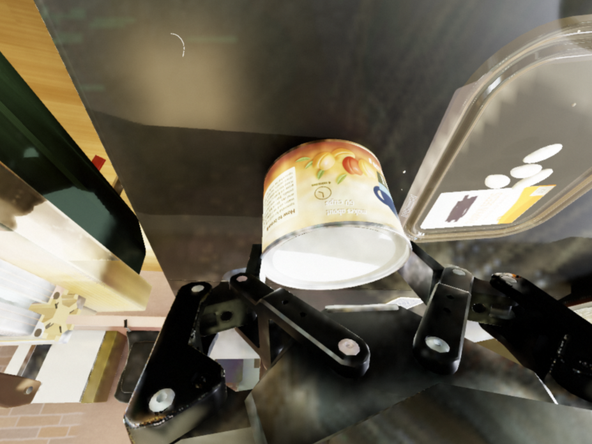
what is distance of the seed at column 530, row 179 to the camera
[mm] Reply in plain English.

I'd say 177 millimetres.

Distance of the small sealed tin at column 297, row 200 relative to the seed at column 530, row 179? [mm] Reply in plain English.

Somewhere around 170 millimetres.

I wonder if the spot at pixel column 285, row 354 is further away from the camera than the spot at pixel column 147, row 42.

no

How far off is the spot at pixel column 307, row 328 from whoever took this picture? [mm] Reply in plain English.

Close to 78 millimetres.

Depth to the spot at pixel column 223, row 117, please. [mm] Reply in plain English.

132 millimetres, roughly.

